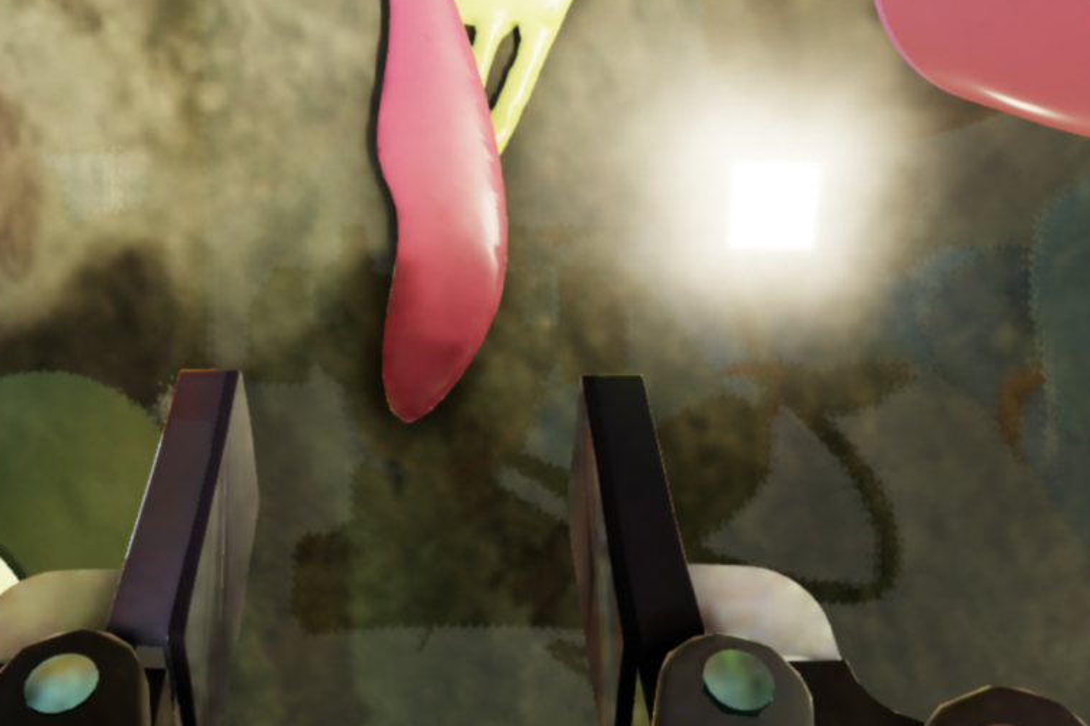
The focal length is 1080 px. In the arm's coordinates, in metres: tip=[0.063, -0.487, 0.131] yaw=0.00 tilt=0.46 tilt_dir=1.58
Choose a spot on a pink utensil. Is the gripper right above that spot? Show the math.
Pink utensil: at (443, 224)
Spot straight below the gripper: (427, 312)
Error right in the image ≈ 0.003 m
Error up in the image ≈ 0.017 m
Image right, in the arm's axes = (cos(yaw), sin(yaw)) = (cos(0.00), sin(0.00)) = (1.000, 0.000)
Image up, in the arm's axes = (-sin(yaw), cos(yaw)) = (0.000, 1.000)
Move = error right · image right + error up · image up = 0.003 · (1.000, 0.000) + 0.017 · (0.000, 1.000) = (0.003, 0.017) m
Goal = tip + move = (0.063, -0.487) + (0.003, 0.017) = (0.066, -0.470) m
Length of the move = √(0.003² + 0.017²) = 0.017 m
Lined up (within 0.02 m)? 0.017 < 0.02, so yes
